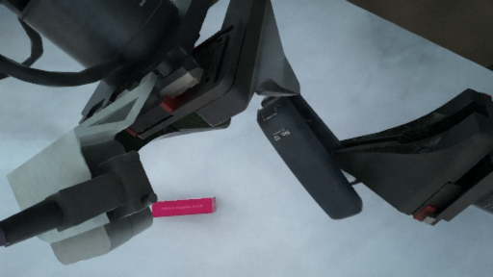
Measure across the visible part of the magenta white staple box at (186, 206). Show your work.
Physical size ≈ 6.9 cm
Edge pixels: (152, 209), (215, 204)
Size in the image = √((215 - 152)² + (209 - 204)²) = 63 px
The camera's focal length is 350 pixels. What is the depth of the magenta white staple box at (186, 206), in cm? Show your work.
Distance = focal length × physical size / size in the image = 350 × 6.9 / 63 = 38.3 cm
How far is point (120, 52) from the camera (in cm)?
16.2
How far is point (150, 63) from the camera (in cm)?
15.5
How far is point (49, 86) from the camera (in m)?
0.123
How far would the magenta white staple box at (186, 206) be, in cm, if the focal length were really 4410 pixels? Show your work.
Distance = focal length × physical size / size in the image = 4410 × 6.9 / 63 = 483.0 cm
